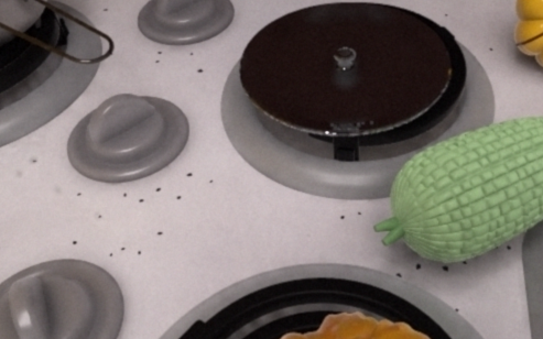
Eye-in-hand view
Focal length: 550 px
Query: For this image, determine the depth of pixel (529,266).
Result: Pixel (529,266) sits about 190 millimeters away.
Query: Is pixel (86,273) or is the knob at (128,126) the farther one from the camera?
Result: That's the knob at (128,126).
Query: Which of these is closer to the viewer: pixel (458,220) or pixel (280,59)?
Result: I'd say pixel (458,220).
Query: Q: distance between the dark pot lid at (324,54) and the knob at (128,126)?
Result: Looks like 92 millimeters.
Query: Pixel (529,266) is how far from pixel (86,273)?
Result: It's about 162 millimeters.
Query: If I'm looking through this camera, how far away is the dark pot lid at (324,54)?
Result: Approximately 255 millimeters.
